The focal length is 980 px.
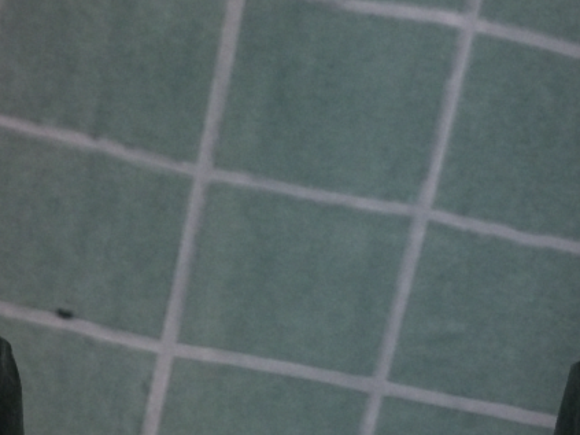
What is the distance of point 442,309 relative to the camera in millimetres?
209

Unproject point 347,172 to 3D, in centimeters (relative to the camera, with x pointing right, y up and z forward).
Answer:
(1.2, 0.9, 20.1)

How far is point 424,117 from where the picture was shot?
199mm

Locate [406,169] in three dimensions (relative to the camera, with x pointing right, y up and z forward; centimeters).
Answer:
(2.4, 1.0, 20.1)

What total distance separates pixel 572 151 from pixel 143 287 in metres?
0.094

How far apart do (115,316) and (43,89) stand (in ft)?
0.162

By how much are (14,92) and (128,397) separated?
0.069m

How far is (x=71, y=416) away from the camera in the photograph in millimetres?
216

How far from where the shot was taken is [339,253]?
206 millimetres

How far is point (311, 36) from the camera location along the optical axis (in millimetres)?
194

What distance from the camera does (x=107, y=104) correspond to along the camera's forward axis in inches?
7.92

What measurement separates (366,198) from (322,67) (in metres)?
0.028

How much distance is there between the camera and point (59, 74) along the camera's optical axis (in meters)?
0.200

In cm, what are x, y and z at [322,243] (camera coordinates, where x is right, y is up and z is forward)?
(0.7, -0.5, 20.5)

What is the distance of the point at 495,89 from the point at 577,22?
21mm

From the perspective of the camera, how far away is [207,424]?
216 millimetres

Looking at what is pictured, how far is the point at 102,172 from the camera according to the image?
0.670 feet

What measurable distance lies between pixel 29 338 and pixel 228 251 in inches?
1.85
